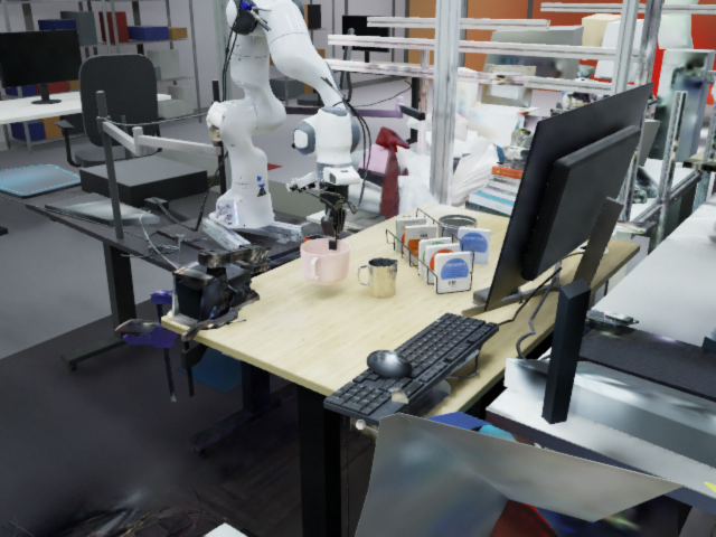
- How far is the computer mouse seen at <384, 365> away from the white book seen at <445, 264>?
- 0.6 m
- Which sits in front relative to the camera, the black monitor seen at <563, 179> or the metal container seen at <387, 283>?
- the black monitor
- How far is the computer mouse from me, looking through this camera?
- 1.3 m
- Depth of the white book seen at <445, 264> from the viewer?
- 1.8 m
